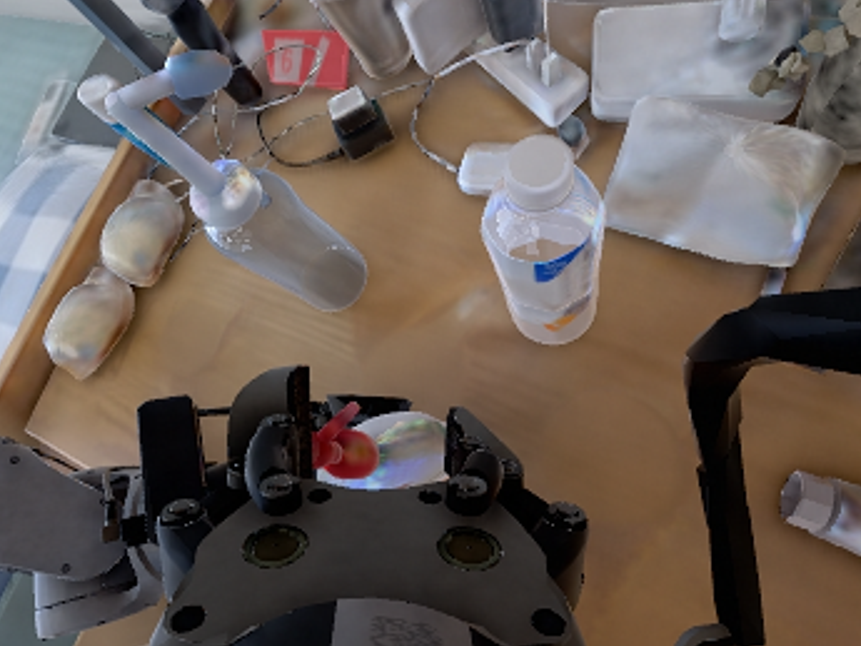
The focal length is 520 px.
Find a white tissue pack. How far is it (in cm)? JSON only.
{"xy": [680, 188], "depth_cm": 34.8}
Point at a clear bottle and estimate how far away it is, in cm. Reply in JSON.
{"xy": [555, 250], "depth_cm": 24.2}
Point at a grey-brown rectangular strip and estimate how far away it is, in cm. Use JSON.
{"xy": [854, 265], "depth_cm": 34.7}
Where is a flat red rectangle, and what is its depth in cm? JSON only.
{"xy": [338, 61], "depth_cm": 53.6}
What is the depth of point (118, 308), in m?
0.524
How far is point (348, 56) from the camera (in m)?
0.538
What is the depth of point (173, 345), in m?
0.517
